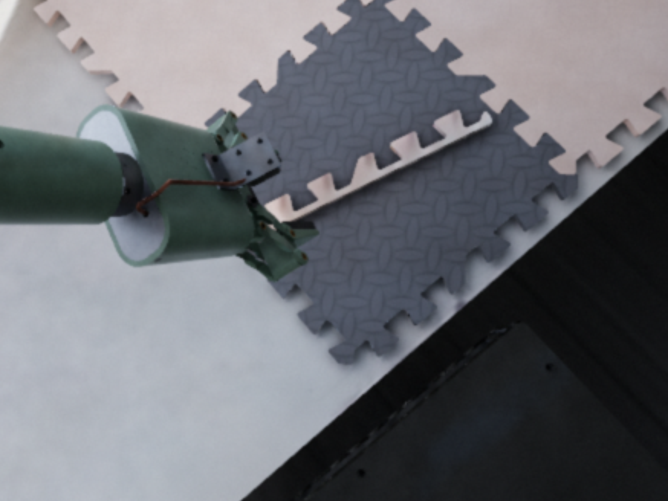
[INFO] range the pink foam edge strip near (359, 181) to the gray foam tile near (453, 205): 9.3cm
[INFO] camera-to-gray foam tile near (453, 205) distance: 62.8cm
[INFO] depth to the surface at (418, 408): 75.8cm
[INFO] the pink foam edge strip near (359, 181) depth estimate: 62.5cm
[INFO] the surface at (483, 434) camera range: 75.3cm
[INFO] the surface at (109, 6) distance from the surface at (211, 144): 36.8cm
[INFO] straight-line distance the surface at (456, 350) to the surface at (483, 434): 39.0cm
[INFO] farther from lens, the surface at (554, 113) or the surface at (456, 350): the surface at (456, 350)
